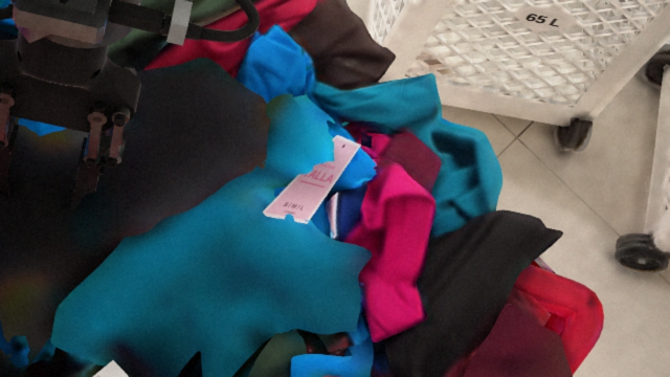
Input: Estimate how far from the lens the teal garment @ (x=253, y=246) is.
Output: Roughly 79.5 centimetres
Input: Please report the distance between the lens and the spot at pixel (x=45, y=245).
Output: Roughly 78.7 centimetres
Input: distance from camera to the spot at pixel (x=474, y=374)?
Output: Roughly 80.4 centimetres
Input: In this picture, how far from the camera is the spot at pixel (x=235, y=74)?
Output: Roughly 85.0 centimetres
